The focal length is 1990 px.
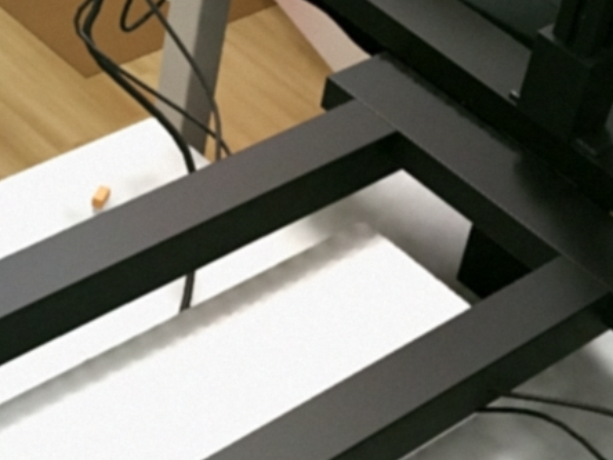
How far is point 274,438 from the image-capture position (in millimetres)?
1037

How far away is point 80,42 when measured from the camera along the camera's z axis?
8.450 feet

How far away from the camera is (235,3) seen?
2702mm

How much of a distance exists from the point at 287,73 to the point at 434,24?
51.11 inches

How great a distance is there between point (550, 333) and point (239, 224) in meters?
0.20

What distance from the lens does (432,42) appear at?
4.244ft

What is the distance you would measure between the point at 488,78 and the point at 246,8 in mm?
1450

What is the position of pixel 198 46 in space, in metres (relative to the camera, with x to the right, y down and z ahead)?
(-0.098, -0.166, 1.802)

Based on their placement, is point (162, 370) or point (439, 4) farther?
point (439, 4)

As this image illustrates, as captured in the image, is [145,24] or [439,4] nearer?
[439,4]

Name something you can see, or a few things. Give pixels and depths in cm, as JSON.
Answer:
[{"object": "black wires", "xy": [140, 101], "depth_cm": 132.6}]

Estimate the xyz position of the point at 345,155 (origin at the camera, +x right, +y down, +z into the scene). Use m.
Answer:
(0.024, -0.046, 1.231)

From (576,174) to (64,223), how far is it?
1.136ft

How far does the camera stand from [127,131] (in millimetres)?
1424

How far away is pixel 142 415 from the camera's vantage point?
3.653 ft

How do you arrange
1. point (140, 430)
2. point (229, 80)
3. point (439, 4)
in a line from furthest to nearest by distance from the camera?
point (229, 80), point (439, 4), point (140, 430)

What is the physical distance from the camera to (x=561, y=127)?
122.4cm

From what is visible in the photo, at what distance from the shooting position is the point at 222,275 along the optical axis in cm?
132.4
